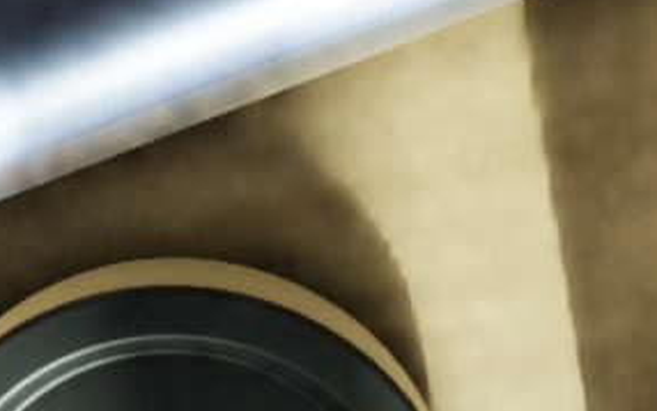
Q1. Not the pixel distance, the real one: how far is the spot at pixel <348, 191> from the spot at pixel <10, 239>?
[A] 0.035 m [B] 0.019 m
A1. [B] 0.019 m

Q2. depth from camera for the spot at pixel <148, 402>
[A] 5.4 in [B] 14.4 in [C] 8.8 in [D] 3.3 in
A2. [D] 3.3 in

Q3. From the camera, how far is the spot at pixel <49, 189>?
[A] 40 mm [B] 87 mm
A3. [B] 87 mm

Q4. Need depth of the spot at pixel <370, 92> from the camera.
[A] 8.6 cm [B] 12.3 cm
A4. [A] 8.6 cm

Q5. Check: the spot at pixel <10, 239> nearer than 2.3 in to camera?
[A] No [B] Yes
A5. [A] No

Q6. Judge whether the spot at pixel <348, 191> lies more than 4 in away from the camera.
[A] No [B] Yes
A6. [A] No

